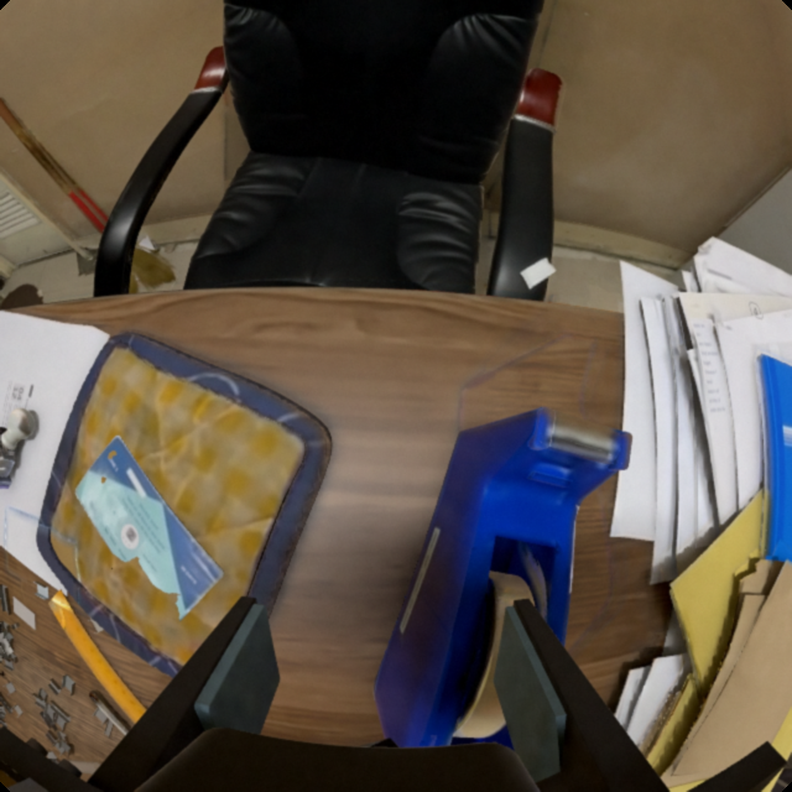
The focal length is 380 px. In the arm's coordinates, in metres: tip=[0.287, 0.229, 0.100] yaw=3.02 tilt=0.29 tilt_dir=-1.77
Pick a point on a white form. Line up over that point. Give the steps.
White form: pixel (723, 438)
Spot straight below the gripper: (385, 558)
Error right in the image ~ 0.242 m
Error up in the image ~ 0.062 m
Image right, in the arm's axes = (cos(yaw), sin(yaw)) = (cos(3.02), sin(3.02)) = (-0.993, 0.121)
Image up, in the arm's axes = (-sin(yaw), cos(yaw)) = (-0.121, -0.993)
Move = error right * image right + error up * image up = 0.242 * (-0.993, 0.121) + 0.062 * (-0.121, -0.993) = (-0.248, -0.032) m
New position = tip + move = (0.287, 0.229) + (-0.248, -0.032) = (0.039, 0.197) m
Distance to move = sqrt((-0.248)**2 + (-0.032)**2) = 0.250 m
Lined up already (within 0.02 m)? 0.250 >= 0.02, so no
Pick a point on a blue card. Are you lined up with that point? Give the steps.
Blue card: pixel (134, 496)
Spot straight below the gripper: (385, 558)
Error right in the image ~ -0.166 m
Error up in the image ~ 0.027 m
Image right, in the arm's axes = (cos(yaw), sin(yaw)) = (cos(3.02), sin(3.02)) = (-0.993, 0.121)
Image up, in the arm's axes = (-sin(yaw), cos(yaw)) = (-0.121, -0.993)
Move = error right * image right + error up * image up = -0.166 * (-0.993, 0.121) + 0.027 * (-0.121, -0.993) = (0.162, -0.047) m
New position = tip + move = (0.287, 0.229) + (0.162, -0.047) = (0.449, 0.182) m
Distance to move = sqrt(0.162**2 + (-0.047)**2) = 0.169 m
Lined up (within 0.02 m)? 0.169 >= 0.02, so no
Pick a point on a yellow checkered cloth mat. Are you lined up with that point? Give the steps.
Yellow checkered cloth mat: pixel (171, 418)
Spot straight below the gripper: (385, 558)
Error right in the image ~ -0.140 m
Error up in the image ~ 0.080 m
Image right, in the arm's axes = (cos(yaw), sin(yaw)) = (cos(3.02), sin(3.02)) = (-0.993, 0.121)
Image up, in the arm's axes = (-sin(yaw), cos(yaw)) = (-0.121, -0.993)
Move = error right * image right + error up * image up = -0.140 * (-0.993, 0.121) + 0.080 * (-0.121, -0.993) = (0.129, -0.096) m
New position = tip + move = (0.287, 0.229) + (0.129, -0.096) = (0.416, 0.133) m
Distance to move = sqrt(0.129**2 + (-0.096)**2) = 0.161 m
Lined up (within 0.02 m)? 0.161 >= 0.02, so no
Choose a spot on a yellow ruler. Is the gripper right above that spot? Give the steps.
Yellow ruler: pixel (62, 611)
Spot straight below the gripper: (385, 558)
Error right in the image ~ -0.260 m
Error up in the image ~ -0.081 m
Image right, in the arm's axes = (cos(yaw), sin(yaw)) = (cos(3.02), sin(3.02)) = (-0.993, 0.121)
Image up, in the arm's axes = (-sin(yaw), cos(yaw)) = (-0.121, -0.993)
Move = error right * image right + error up * image up = -0.260 * (-0.993, 0.121) + (-0.081) * (-0.121, -0.993) = (0.268, 0.049) m
New position = tip + move = (0.287, 0.229) + (0.268, 0.049) = (0.555, 0.278) m
Distance to move = sqrt(0.268**2 + 0.049**2) = 0.272 m
Lined up (within 0.02 m)? 0.272 >= 0.02, so no
